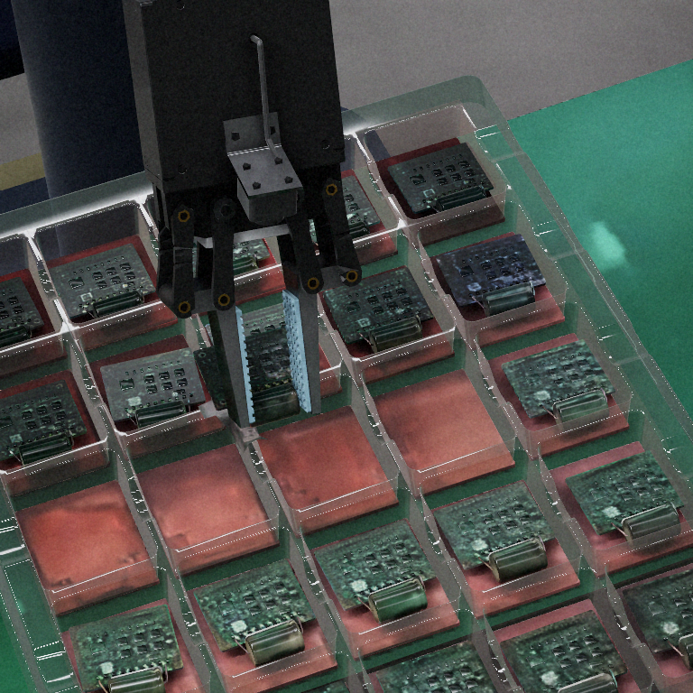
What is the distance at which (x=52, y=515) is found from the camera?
1485 millimetres

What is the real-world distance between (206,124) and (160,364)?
0.24 m

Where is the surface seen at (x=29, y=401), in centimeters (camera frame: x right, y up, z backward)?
(-17.4, -3.0, -153.1)

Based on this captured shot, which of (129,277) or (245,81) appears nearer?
(245,81)

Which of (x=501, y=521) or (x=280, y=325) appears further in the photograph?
(x=280, y=325)

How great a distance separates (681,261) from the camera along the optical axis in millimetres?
1589

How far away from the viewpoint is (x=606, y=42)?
2788mm

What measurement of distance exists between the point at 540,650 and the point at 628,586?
0.209 ft

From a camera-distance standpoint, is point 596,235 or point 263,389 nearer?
point 263,389

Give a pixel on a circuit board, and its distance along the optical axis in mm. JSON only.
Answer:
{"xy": [440, 188], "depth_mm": 1625}

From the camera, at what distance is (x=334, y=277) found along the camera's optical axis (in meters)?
1.39

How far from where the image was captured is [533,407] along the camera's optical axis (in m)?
1.51

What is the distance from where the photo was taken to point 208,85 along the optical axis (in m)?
1.34

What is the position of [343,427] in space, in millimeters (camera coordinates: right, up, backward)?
(-2, -44, -1515)

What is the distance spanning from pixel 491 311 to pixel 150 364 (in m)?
0.19

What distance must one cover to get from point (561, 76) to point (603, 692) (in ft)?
4.79

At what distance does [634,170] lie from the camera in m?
1.64

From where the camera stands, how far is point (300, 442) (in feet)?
4.95
